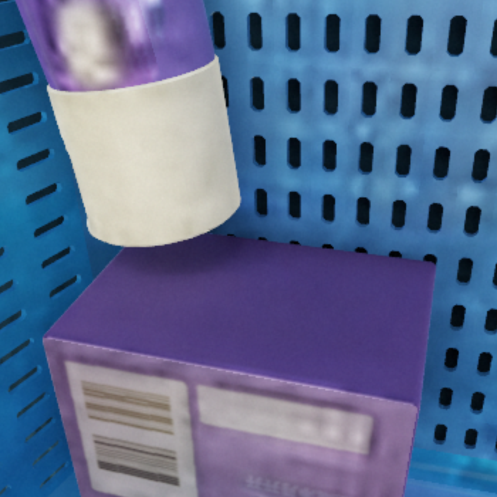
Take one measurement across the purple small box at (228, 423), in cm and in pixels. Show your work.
Physical size ≈ 6.7 cm
Edge pixels: (56, 401), (413, 447)
Apparent size = √((413 - 56)² + (447 - 401)²) = 360 px
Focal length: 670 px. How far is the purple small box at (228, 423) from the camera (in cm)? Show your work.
Distance from the camera = focal length · physical size / apparent size = 670 · 6.7 / 360 = 12.5 cm
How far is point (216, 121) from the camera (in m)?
0.121
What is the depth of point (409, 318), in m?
0.126
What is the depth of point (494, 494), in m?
0.173
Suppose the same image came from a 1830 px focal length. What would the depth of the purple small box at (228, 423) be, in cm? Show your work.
Distance from the camera = focal length · physical size / apparent size = 1830 · 6.7 / 360 = 34.1 cm
